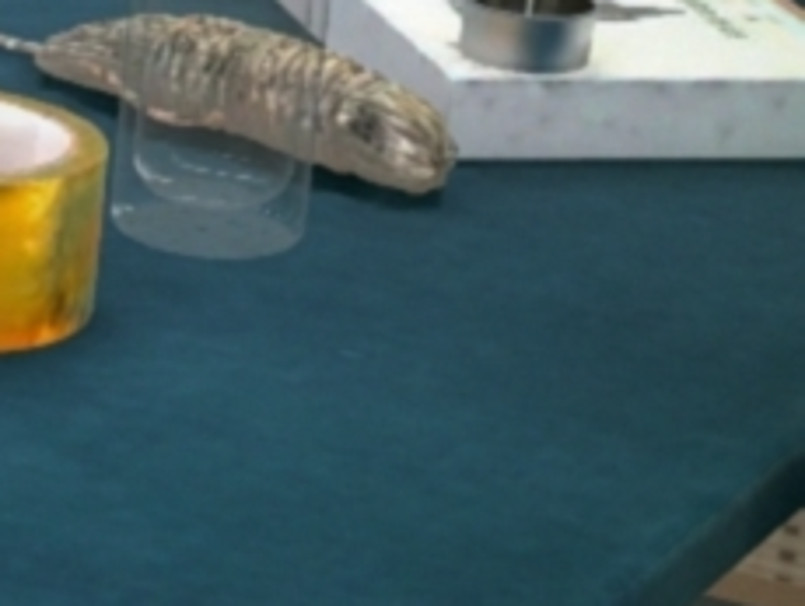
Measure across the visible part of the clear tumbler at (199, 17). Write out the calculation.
Actual span ≈ 6.5 cm
Edges: (130, 11), (325, 30)
Apparent span = sqrt((325 - 130)^2 + (30 - 11)^2) = 196 px
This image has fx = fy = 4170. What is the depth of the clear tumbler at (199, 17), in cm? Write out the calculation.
Distance = focal length * actual span / apparent span = 4170 * 6.5 / 196 = 138.3 cm
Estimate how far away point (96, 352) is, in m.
1.304
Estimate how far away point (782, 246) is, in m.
1.448
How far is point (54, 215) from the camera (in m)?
1.290
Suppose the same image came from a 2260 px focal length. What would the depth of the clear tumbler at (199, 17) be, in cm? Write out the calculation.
Distance = focal length * actual span / apparent span = 2260 * 6.5 / 196 = 74.9 cm
